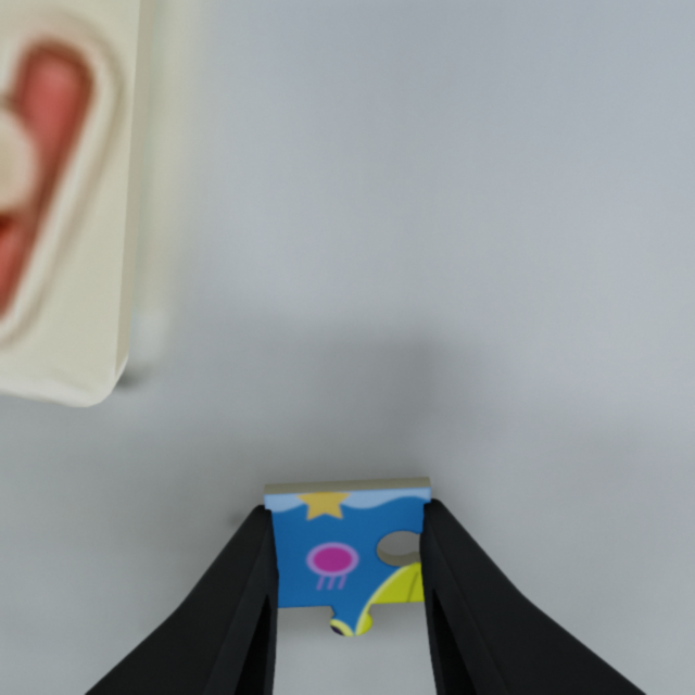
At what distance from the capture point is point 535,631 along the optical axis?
0.067m

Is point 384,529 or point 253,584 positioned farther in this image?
point 384,529

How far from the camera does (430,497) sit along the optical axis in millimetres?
104

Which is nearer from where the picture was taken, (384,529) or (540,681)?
(540,681)

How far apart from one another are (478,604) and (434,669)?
0.111 ft

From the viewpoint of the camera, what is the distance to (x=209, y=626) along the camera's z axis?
0.230ft

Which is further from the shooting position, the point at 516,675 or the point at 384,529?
the point at 384,529

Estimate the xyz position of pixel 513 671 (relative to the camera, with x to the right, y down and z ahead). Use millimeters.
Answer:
(16, 32, 61)

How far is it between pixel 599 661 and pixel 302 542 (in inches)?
2.24

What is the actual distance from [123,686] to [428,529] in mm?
53

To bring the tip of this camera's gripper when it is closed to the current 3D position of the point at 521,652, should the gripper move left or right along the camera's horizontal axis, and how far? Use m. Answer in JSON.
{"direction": "right", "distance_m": 0.018}

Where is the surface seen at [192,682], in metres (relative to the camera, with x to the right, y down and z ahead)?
(-0.015, 0.033, 0.061)

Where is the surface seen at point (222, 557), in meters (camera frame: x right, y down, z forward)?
(-0.018, 0.030, 0.087)

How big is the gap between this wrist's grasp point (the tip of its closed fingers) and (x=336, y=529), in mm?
5

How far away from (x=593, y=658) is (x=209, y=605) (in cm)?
4.4

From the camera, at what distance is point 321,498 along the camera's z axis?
0.103m

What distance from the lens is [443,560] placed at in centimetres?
8.6

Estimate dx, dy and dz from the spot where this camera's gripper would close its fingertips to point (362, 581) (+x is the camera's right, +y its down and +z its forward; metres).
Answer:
(0.003, 0.011, 0.002)

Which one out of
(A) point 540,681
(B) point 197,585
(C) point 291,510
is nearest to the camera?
(A) point 540,681

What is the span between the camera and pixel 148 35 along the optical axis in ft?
0.228

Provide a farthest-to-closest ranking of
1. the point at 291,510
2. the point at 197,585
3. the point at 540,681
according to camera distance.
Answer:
the point at 291,510, the point at 197,585, the point at 540,681

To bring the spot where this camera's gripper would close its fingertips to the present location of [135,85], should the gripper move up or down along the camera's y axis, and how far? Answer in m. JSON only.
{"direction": "up", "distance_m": 0.062}

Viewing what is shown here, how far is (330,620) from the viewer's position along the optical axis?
118 mm

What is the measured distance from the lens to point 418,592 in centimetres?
11.5

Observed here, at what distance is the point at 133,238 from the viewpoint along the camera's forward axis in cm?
8.1

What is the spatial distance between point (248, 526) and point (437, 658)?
3.6 cm
